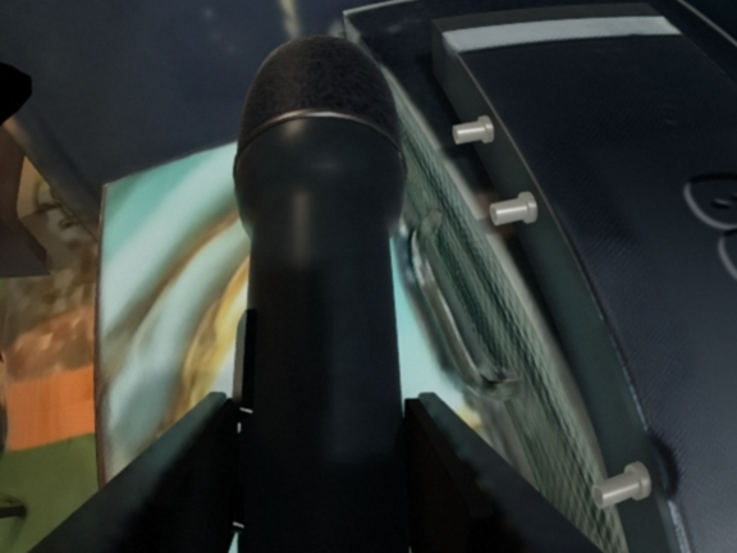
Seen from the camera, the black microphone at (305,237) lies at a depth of 4.0 inches.
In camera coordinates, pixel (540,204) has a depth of 7.8 inches.
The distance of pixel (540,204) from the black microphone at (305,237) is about 5.2 inches.
